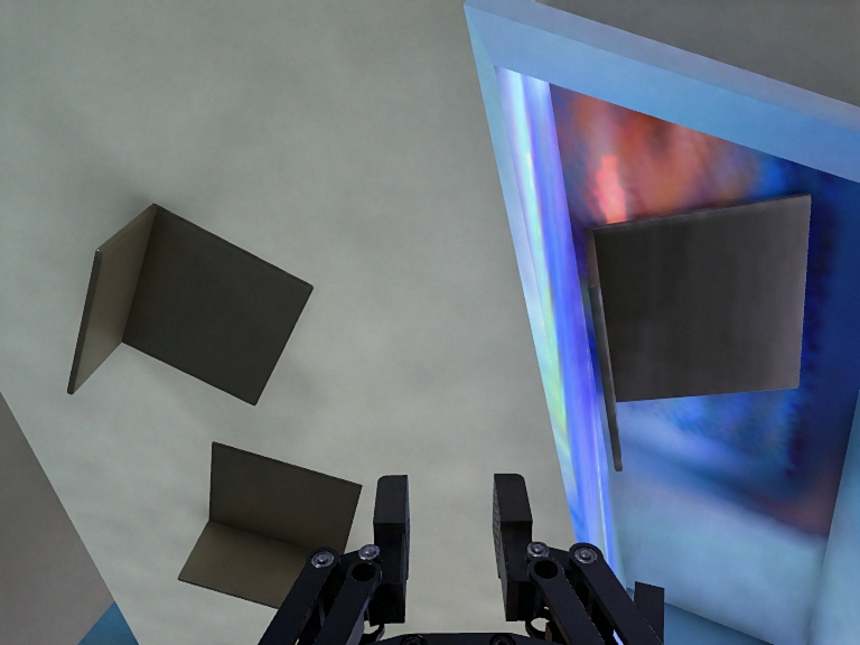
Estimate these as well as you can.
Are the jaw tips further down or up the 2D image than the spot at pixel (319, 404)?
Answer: The jaw tips are further down in the 2D image.
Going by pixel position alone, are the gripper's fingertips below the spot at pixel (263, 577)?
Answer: No.
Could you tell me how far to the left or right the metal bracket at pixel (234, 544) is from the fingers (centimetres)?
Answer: Just about 11.4 cm left.
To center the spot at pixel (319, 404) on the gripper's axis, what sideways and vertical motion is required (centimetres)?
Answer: Go 5.7 cm left and 4.4 cm down.
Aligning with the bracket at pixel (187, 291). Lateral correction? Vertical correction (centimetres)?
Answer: Correction is 10.8 cm left and 1.4 cm up.
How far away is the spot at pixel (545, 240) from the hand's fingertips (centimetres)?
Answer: roughly 7.5 cm
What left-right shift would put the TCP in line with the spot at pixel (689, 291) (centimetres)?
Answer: It's 8.6 cm right.
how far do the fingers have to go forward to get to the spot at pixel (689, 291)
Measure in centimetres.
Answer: 7.7 cm.
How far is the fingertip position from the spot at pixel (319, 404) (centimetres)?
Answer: Around 14.2 cm, I'd say.
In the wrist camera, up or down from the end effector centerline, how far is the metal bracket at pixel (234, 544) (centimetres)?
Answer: A correction of 14.6 cm down.
